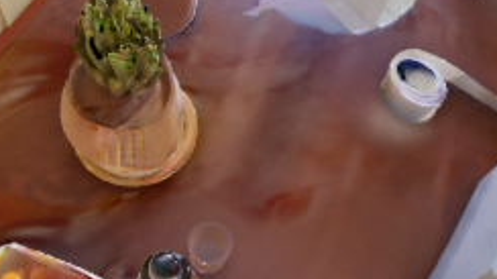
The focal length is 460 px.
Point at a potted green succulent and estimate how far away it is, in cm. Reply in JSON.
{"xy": [115, 117], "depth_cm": 23.8}
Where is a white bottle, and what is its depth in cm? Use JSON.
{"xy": [363, 1], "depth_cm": 32.4}
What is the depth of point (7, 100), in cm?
29.8
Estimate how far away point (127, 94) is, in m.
0.24
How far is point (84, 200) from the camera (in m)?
0.26
